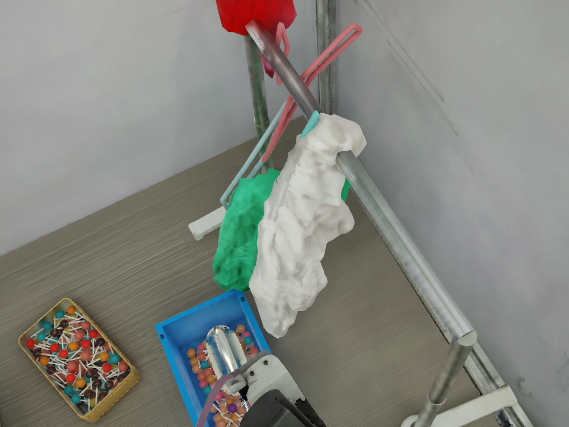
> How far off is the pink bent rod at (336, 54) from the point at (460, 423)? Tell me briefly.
roughly 63.3cm
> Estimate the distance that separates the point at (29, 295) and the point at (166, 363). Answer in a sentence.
I get 29.8cm.
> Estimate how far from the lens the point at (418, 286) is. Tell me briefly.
About 121.2cm.
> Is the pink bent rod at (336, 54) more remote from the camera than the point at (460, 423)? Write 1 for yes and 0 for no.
0
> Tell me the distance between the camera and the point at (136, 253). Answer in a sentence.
That's 125.8cm.
